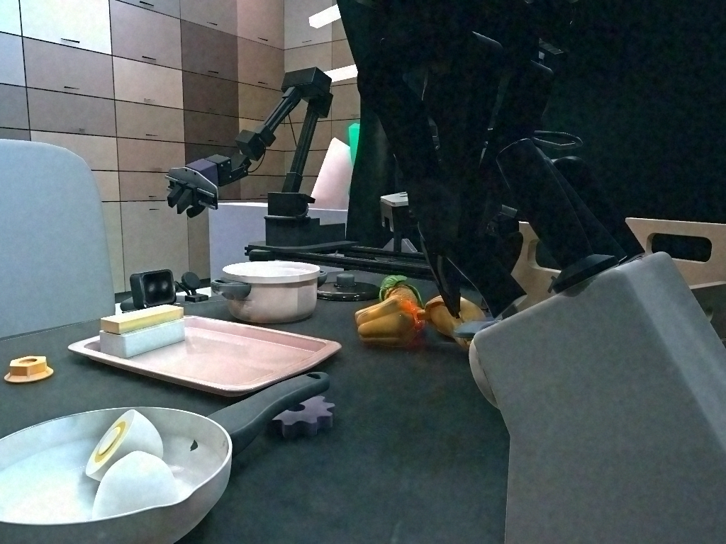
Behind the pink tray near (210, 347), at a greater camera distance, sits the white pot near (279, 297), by 0.090 m.
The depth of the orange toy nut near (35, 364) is 0.434 m.
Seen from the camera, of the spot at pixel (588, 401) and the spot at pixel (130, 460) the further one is the spot at pixel (130, 460).
